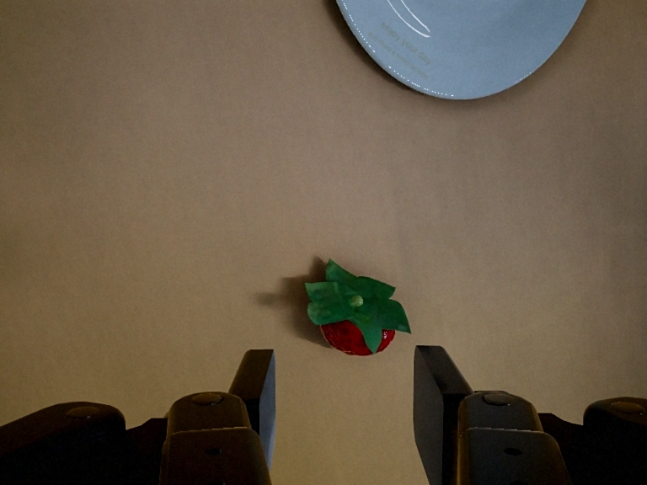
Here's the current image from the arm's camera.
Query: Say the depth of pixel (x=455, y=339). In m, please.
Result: 0.36 metres
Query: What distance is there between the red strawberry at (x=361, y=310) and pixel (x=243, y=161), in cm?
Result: 8 centimetres
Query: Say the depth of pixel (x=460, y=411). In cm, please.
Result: 11 centimetres
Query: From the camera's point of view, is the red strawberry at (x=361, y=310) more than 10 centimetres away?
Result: yes
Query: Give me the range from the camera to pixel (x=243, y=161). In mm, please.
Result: 277 millimetres
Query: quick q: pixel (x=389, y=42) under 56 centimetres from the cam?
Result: yes
